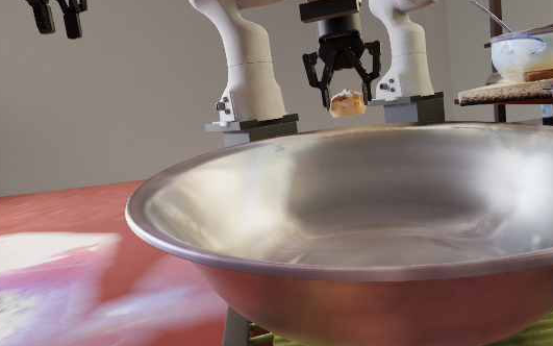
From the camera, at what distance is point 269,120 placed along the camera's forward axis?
1.025m

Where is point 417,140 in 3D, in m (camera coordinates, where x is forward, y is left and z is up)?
(0.468, -0.161, 0.038)

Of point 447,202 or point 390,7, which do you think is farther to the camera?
point 390,7

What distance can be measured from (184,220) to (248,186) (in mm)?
113

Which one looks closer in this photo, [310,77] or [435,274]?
[435,274]

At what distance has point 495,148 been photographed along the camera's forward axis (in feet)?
1.337

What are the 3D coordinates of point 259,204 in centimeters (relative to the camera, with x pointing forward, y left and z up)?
(44.1, 1.7, -3.3)

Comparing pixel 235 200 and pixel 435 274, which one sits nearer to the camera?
pixel 435 274

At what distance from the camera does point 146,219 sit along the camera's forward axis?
255 mm

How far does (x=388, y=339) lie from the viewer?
0.204m

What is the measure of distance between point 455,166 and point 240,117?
657 millimetres

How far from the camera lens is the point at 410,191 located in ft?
1.507

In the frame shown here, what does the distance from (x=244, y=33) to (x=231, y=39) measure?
3.4 cm

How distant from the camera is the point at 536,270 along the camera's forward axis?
0.174 m

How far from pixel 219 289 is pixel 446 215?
273mm

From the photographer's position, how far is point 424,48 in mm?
1328

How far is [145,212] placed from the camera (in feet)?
0.894

